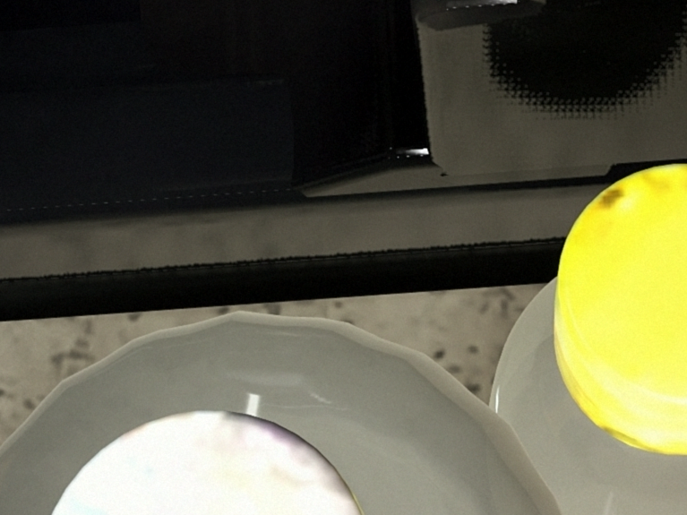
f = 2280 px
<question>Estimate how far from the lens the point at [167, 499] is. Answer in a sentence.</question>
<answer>I'd estimate 27.2cm.</answer>
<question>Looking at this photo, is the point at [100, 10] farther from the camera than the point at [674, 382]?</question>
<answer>Yes.</answer>
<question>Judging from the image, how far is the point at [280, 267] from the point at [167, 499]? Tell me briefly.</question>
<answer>22.2cm</answer>
